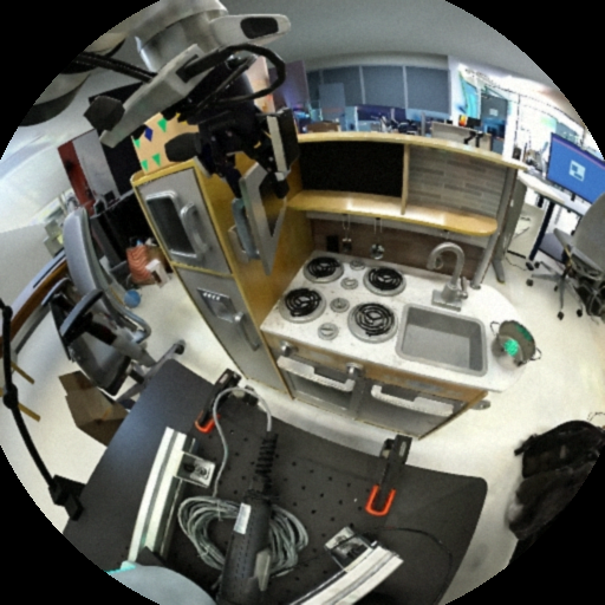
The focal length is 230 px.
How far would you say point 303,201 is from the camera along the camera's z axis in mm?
582

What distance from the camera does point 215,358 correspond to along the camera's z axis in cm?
123.7

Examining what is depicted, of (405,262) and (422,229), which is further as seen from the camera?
(405,262)

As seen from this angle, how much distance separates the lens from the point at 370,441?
0.83 m

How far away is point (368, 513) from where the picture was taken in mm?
185

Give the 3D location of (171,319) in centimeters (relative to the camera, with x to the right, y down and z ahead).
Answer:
(-96.7, 12.7, 151.6)

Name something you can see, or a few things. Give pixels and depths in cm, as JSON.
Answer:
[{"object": "grey cable", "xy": [218, 511], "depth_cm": 19.0}, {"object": "toy kitchen door", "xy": [182, 241], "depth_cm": 48.4}, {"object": "oven door", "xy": [320, 390], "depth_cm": 80.2}, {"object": "cardboard box", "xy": [92, 402], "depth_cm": 49.8}]

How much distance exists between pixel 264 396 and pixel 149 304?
4.523 feet

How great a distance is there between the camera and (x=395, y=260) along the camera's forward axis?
721 mm

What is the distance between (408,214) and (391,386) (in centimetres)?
44.0

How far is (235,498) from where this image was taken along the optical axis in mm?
214

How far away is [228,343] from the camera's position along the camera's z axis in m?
0.84

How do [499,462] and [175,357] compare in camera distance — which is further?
[175,357]

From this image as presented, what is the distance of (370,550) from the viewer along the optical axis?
130 millimetres

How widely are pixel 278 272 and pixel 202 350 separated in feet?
3.02

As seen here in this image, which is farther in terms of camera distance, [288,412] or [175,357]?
[175,357]

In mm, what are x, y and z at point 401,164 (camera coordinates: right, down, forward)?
(251, -350, 477)

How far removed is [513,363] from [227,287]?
0.73m
